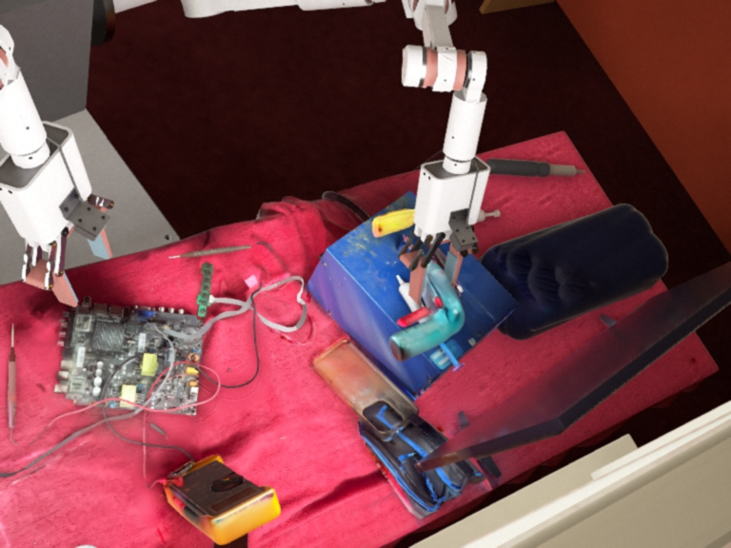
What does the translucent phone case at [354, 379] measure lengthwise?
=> Around 0.17 m long.
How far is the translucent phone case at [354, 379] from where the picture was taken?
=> Somewhere near 1.30 m.
